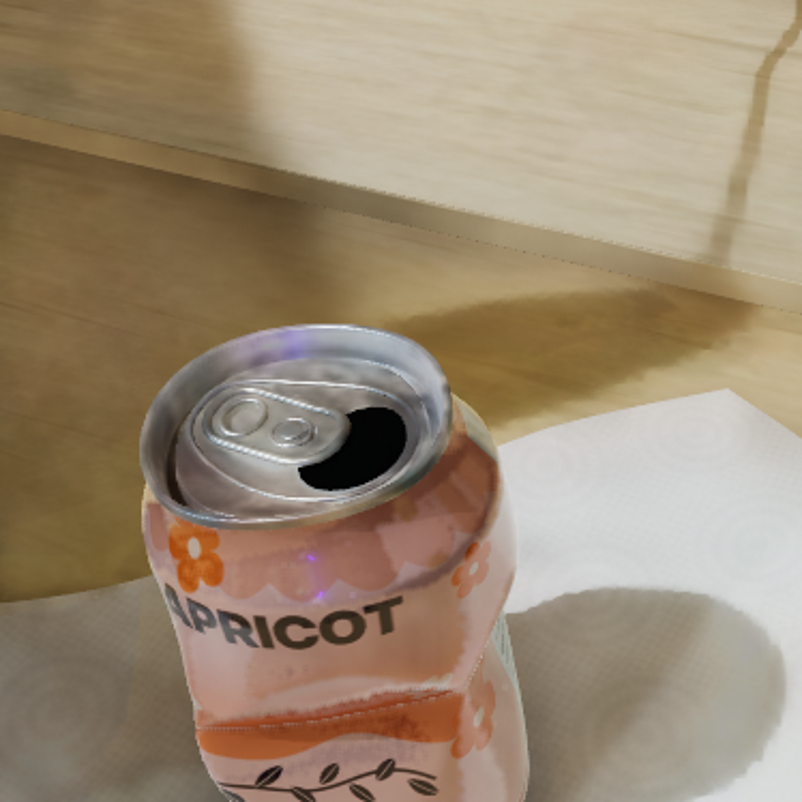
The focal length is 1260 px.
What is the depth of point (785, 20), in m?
0.557
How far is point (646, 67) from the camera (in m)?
0.529
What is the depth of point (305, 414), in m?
0.223
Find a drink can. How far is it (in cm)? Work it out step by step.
Pixel: (318, 466)
Endpoints: (182, 652), (518, 562)
Apparent size = √((518 - 182)² + (652 - 562)²) = 348 px
True size ≈ 6.2 cm
Depth = focal length × true size / apparent size = 1260 × 6.2 / 348 = 22.4 cm
